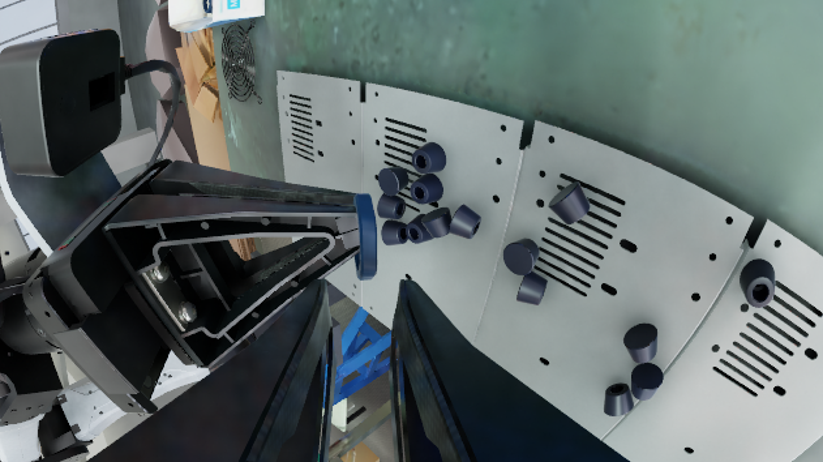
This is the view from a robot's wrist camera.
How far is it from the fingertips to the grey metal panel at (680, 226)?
0.138 m.
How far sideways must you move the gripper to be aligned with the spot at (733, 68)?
Right: 0.144 m.
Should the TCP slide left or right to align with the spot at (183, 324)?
Left.
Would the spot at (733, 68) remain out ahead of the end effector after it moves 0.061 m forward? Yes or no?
No.
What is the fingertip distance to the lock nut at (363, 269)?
0.015 m.
